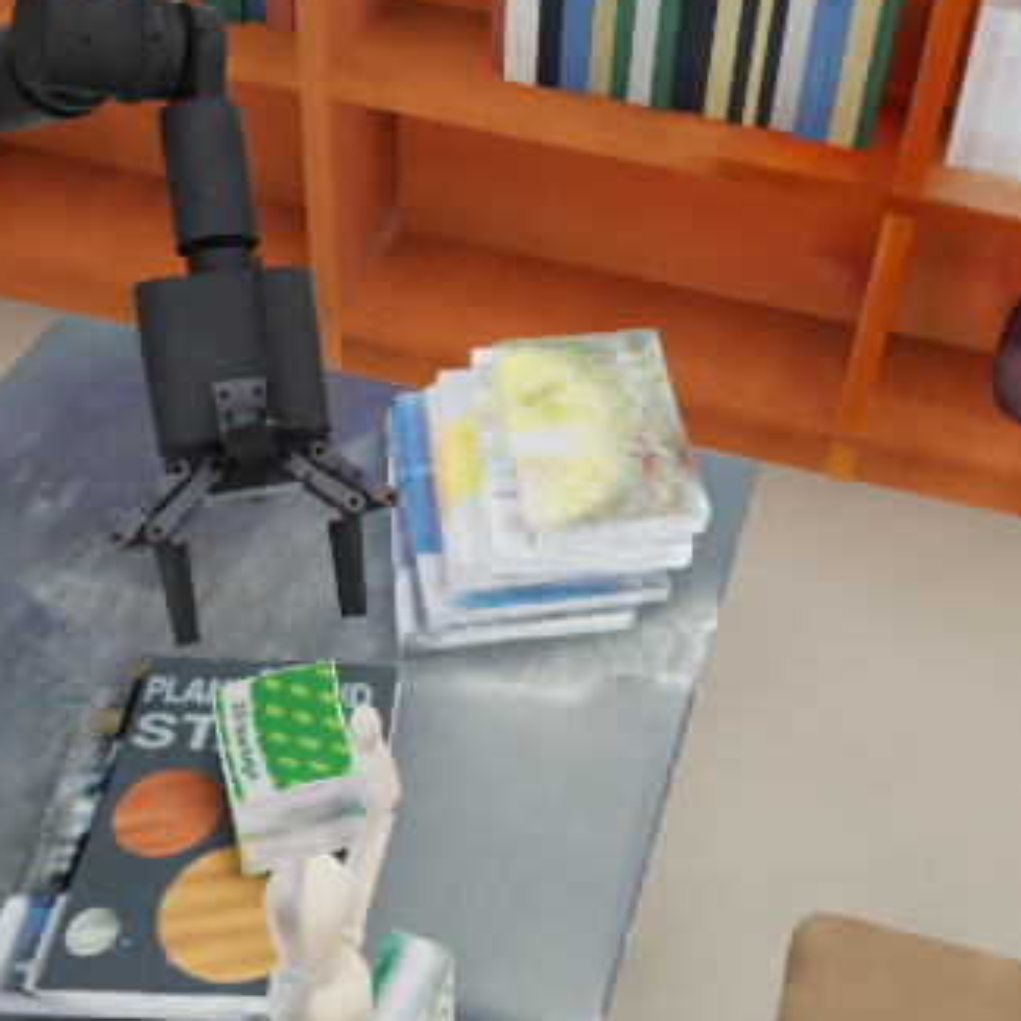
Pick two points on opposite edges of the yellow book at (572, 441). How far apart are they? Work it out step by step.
Real size ≈ 12.7 cm
Edge pixels: (510, 453), (679, 422)
Size in the image = √((679 − 510)² + (453 − 422)²) = 172 px
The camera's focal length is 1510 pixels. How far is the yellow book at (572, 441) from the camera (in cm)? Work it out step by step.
Distance from the camera = focal length × real size / size in the image = 1510 × 12.7 / 172 = 111.5 cm
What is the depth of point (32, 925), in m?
0.85
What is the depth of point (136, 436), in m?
1.20
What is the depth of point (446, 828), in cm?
96.4
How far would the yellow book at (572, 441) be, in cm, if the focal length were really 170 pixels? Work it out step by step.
Distance from the camera = focal length × real size / size in the image = 170 × 12.7 / 172 = 12.6 cm
